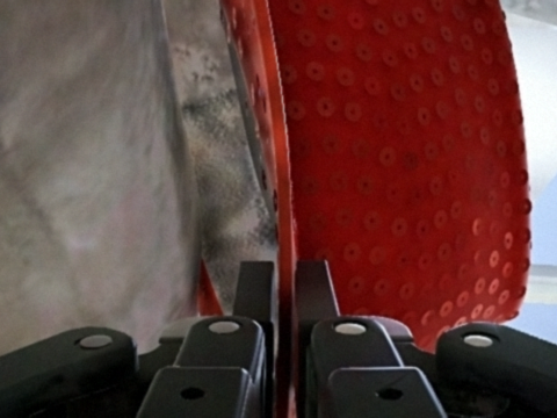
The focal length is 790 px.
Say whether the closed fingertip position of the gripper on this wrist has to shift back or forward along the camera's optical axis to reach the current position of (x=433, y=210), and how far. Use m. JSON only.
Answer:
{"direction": "forward", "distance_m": 0.034}

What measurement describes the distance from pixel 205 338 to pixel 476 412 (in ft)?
0.131

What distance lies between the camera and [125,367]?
0.112m

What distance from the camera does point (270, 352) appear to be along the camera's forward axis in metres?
0.130

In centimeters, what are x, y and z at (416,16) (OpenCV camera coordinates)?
(3.6, -5.0, 20.6)

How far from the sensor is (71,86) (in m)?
0.200

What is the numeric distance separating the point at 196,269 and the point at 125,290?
0.047 metres

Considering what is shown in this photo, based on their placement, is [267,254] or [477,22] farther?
[267,254]

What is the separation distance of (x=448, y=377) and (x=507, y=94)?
0.131 metres

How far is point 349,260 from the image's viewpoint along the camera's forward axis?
0.190 meters

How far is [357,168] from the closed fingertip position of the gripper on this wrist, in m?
0.041

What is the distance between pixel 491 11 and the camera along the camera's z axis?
8.86 inches

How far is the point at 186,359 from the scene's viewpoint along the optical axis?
10.9cm

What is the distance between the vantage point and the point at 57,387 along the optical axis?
0.105m

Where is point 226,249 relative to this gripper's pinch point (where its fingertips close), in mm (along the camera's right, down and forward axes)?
(-22, -5, 146)

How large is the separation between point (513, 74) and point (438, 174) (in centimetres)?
4.6

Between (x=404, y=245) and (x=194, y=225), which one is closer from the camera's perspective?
(x=404, y=245)

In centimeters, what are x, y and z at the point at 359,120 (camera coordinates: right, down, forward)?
(1.9, -2.1, 18.9)

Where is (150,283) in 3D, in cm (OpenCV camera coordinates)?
(-4.4, 2.6, 27.3)

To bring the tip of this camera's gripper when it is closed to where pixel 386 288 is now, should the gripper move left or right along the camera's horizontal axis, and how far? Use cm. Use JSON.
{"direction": "right", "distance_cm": 2.6}

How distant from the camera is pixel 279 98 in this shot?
14.7cm

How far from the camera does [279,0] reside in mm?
191

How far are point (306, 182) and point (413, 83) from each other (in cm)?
4.1

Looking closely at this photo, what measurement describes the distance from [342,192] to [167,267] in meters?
0.108

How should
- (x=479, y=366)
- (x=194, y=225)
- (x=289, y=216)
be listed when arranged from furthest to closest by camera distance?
(x=194, y=225), (x=289, y=216), (x=479, y=366)

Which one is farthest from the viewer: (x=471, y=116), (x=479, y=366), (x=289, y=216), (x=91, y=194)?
(x=91, y=194)

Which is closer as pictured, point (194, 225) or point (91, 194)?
point (91, 194)
